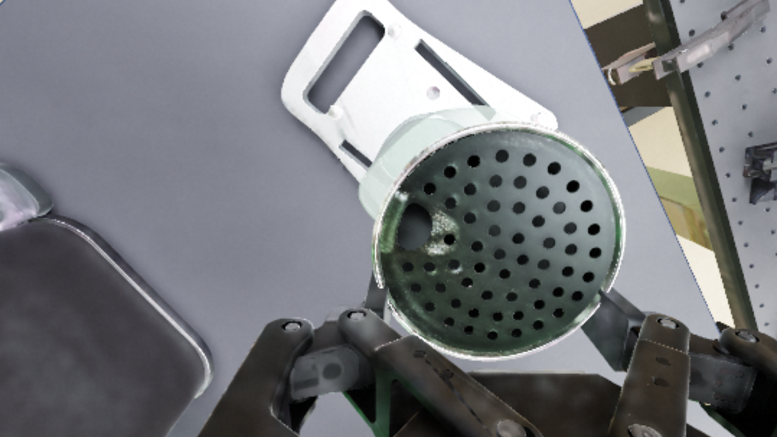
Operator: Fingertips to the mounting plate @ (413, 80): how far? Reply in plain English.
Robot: 24.0cm, roughly.
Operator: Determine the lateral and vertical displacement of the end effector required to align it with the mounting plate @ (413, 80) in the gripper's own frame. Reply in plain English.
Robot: Move 2.9cm left and 9.8cm up.
